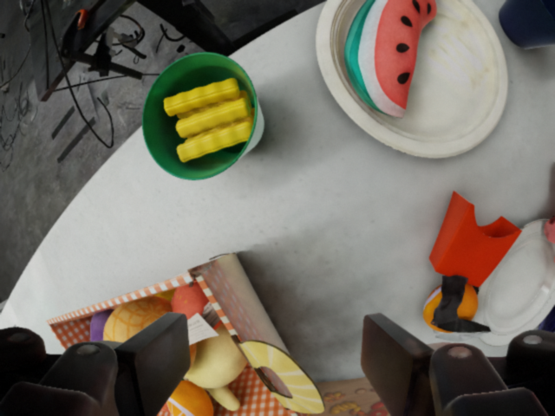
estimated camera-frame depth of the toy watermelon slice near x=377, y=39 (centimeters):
14.4
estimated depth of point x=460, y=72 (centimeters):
17.1
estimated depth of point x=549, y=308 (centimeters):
17.7
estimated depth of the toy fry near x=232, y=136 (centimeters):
16.3
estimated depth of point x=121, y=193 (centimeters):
25.8
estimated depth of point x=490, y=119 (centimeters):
16.0
